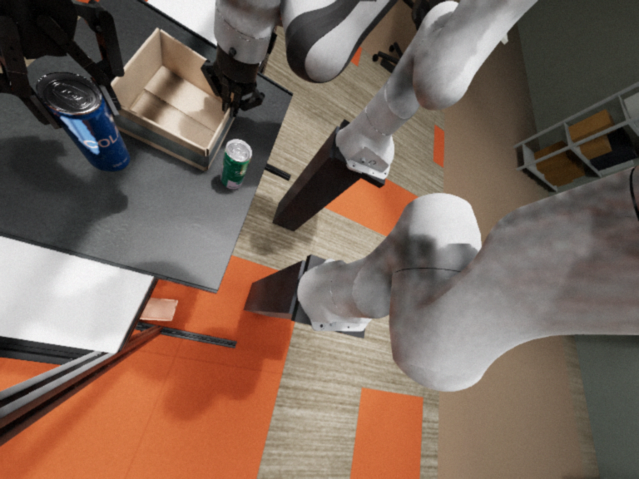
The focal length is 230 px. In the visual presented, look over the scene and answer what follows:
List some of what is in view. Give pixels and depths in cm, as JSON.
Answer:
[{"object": "blue can", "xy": [96, 146], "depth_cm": 30.4}, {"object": "green can", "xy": [240, 150], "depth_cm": 47.9}]

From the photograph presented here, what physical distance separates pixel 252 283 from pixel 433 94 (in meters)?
1.07

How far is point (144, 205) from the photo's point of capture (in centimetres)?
49.1

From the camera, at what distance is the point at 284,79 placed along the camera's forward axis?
1678 millimetres

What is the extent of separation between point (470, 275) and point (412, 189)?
6.491ft

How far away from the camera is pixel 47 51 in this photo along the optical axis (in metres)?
0.22

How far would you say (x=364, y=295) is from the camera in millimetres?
384

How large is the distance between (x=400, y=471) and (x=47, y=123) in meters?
1.96

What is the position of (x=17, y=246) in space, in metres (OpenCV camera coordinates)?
(-0.517, 0.012, 0.399)

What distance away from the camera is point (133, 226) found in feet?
1.55

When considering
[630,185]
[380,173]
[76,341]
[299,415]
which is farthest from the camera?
[299,415]

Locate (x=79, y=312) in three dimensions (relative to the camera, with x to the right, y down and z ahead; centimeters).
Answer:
(-42.5, 12.9, 41.2)

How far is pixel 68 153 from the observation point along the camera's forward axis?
17.98 inches

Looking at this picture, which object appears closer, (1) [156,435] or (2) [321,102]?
(1) [156,435]

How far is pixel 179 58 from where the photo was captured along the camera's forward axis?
54.6 cm

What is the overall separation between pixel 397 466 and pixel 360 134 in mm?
1761

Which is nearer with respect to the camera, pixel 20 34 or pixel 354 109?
pixel 20 34

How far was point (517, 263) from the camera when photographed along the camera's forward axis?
0.18 meters
